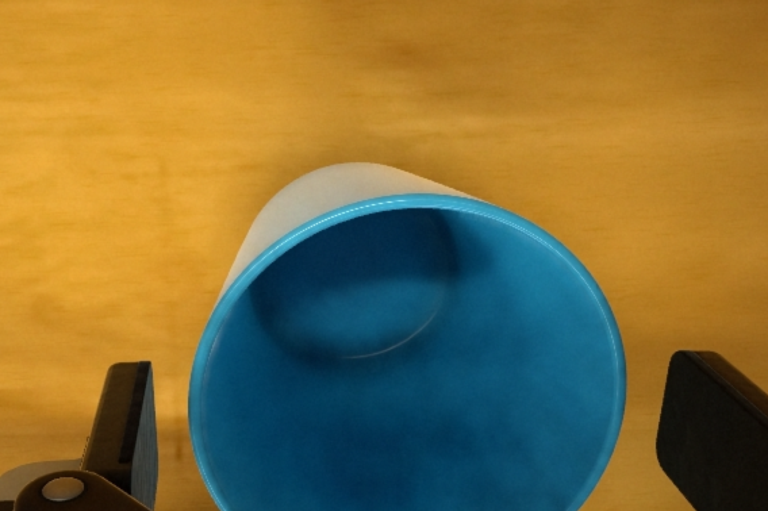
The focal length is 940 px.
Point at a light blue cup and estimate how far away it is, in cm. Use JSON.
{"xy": [345, 312], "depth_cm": 24.4}
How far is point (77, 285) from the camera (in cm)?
24.2
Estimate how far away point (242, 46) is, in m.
0.224
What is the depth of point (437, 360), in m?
0.234
